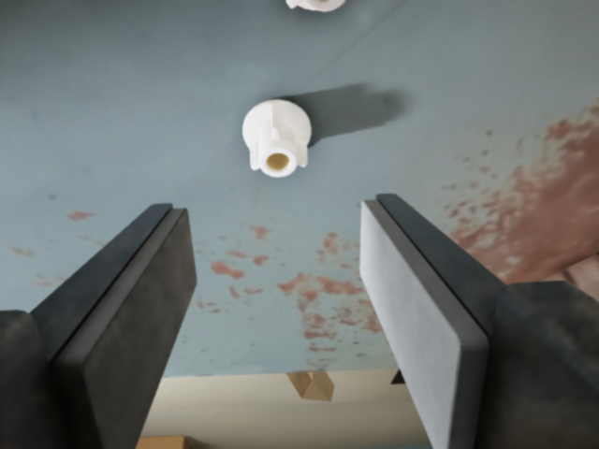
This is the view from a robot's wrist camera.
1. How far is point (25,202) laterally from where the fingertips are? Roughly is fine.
10 centimeters left
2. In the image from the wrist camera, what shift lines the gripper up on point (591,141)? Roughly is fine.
12 centimeters right; 1 centimeter up
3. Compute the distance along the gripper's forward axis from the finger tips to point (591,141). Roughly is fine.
Approximately 7 centimeters
